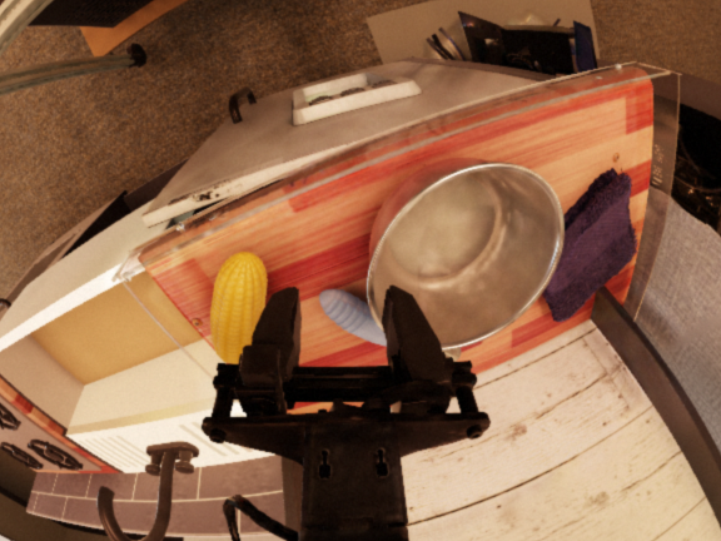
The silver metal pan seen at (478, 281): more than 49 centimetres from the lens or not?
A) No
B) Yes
A
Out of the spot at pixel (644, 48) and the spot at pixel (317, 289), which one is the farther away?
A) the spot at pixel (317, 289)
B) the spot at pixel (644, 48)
B
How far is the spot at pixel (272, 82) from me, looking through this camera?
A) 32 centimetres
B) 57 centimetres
B
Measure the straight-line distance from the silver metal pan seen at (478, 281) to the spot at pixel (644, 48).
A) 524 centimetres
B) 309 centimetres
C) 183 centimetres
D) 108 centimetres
D
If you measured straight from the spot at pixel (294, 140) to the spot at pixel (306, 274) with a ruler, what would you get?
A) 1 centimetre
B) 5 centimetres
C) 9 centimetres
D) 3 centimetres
C
